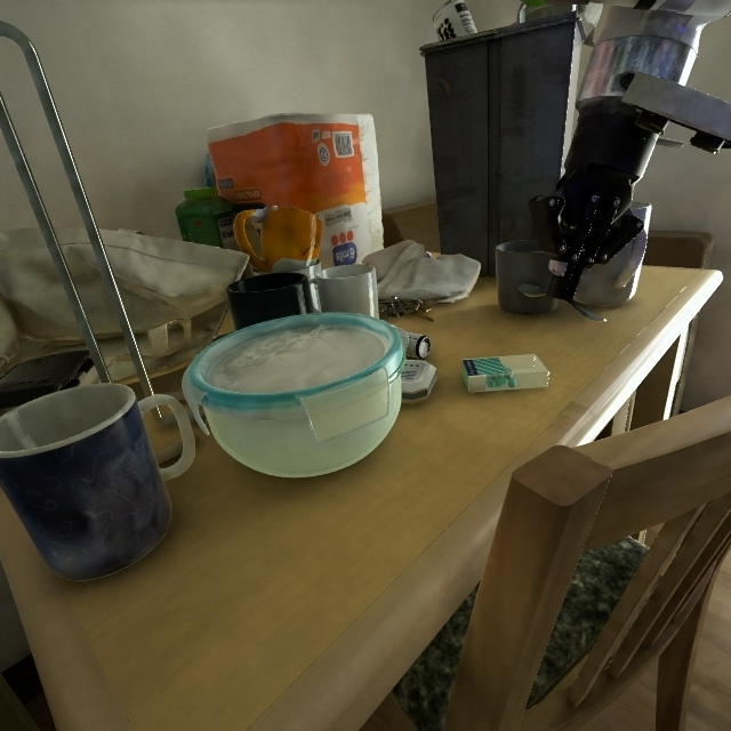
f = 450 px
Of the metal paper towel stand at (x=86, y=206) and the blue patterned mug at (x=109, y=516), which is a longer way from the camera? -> metal paper towel stand
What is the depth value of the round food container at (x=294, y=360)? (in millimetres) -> 340
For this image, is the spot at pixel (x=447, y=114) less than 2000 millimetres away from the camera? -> yes
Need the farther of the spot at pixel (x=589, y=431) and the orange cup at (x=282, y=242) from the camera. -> orange cup at (x=282, y=242)
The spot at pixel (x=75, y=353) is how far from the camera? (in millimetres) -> 531
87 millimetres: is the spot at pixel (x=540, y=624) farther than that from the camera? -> yes
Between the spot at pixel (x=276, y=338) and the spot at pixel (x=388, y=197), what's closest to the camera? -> spot at pixel (x=276, y=338)
